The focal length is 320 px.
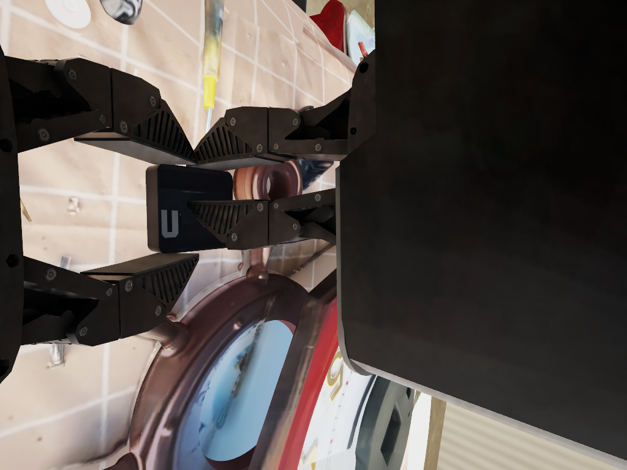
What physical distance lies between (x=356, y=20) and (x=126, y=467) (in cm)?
91.4

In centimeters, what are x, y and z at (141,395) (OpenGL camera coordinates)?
(-10.6, -9.9, -19.5)

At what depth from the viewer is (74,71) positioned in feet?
0.34

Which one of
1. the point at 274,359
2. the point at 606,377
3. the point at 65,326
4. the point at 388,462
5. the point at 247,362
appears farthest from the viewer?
the point at 388,462

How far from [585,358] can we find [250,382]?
281 mm

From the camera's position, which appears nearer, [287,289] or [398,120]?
[398,120]

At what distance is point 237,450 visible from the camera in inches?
10.26

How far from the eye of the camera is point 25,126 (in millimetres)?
85

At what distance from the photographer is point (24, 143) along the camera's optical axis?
0.279ft

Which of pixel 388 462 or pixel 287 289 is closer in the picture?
pixel 287 289

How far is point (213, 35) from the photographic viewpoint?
8.57 inches

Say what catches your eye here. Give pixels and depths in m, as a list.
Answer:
- yellow collared screwdriver (215, 25): 0.218 m

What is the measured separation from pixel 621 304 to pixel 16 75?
12.9 centimetres

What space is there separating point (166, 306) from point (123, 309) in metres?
0.03

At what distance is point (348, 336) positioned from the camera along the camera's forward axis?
1.23 inches

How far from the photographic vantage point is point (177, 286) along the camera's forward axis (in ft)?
0.57

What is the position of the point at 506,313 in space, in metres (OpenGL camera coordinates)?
(0.013, -0.005, -0.021)

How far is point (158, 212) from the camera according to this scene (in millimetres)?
193
